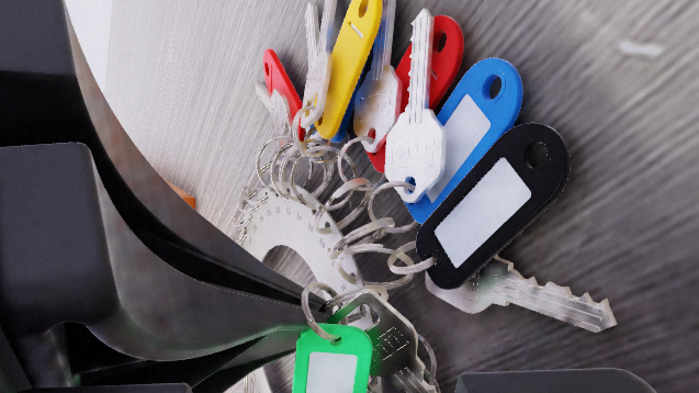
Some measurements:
Question: Please tell me the depth of the red tag at (x=443, y=79) as seen from the camera.
Answer: around 14.7 cm

Question: Out of the spot at (x=384, y=375) and the spot at (x=113, y=171), which one is the farther away?
Answer: the spot at (x=384, y=375)

Question: Find the distance between the spot at (x=74, y=81) and the camera.
Answer: around 6.4 cm

Question: As seen in the photo, which lies farther from the camera: the spot at (x=642, y=13) or the spot at (x=472, y=366)?
Answer: the spot at (x=472, y=366)

Question: Please tell me whether the spot at (x=289, y=227) or the black plastic key tag at (x=514, y=198) is farther from the camera.
Answer: the spot at (x=289, y=227)

